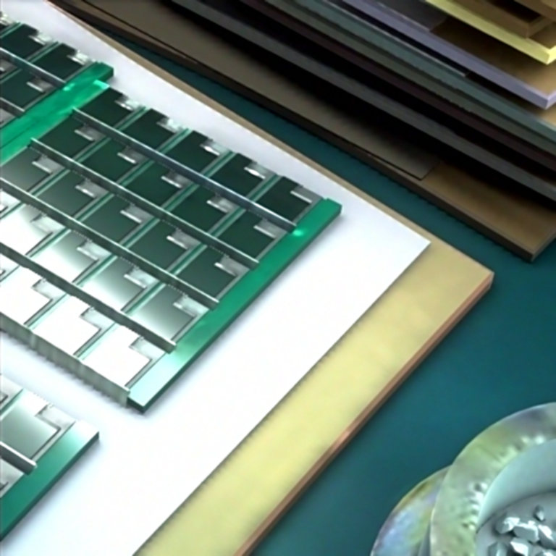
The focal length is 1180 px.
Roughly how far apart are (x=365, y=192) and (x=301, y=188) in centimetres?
2.9

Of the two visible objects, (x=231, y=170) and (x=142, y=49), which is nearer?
(x=231, y=170)

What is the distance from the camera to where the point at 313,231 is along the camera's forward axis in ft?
1.23

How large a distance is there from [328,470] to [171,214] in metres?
0.10

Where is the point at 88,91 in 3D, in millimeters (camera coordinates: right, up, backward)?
(-66, 65, -415)

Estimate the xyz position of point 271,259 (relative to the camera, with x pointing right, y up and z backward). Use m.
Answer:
(-0.002, 0.006, -0.366)

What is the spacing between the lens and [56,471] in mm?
307

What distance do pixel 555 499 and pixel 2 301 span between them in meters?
0.17

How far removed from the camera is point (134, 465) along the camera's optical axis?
0.32 meters

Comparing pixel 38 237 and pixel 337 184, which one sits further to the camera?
pixel 337 184

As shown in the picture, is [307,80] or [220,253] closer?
[220,253]

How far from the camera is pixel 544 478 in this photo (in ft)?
1.02

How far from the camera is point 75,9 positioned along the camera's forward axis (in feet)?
1.51

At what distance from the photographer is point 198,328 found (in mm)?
344

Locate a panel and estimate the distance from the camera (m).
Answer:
(81, 221), 0.370 m

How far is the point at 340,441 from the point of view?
0.33 m

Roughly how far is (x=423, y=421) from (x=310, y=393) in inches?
1.32

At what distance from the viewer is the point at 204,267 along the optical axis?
359 mm
